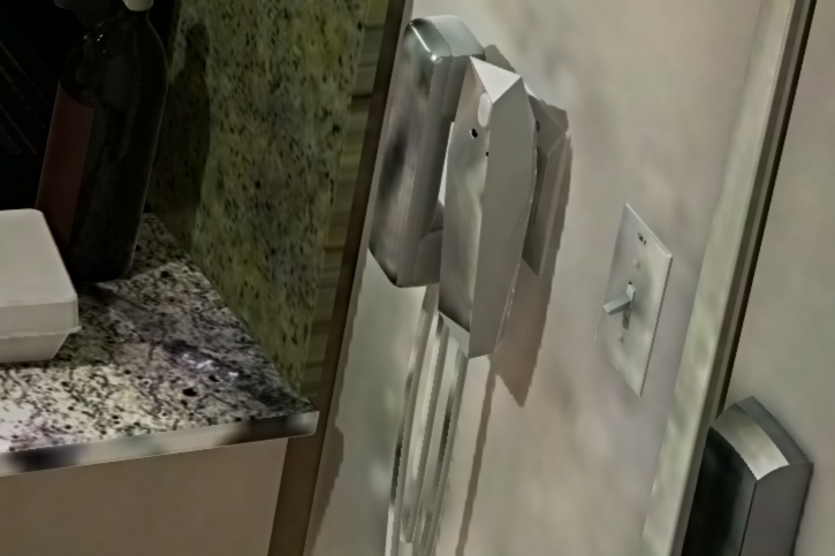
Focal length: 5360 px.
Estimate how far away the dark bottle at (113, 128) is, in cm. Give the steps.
Actual size ≈ 8.3 cm
Opposite edges: (52, 116), (157, 137)
Apparent size = sqrt((157 - 52)^2 + (137 - 116)^2) = 107 px
Distance from the camera = focal length * actual size / apparent size = 5360 * 8.3 / 107 = 415.8 cm
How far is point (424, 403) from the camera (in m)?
3.870
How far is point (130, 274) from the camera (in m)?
4.170
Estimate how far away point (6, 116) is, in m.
4.232
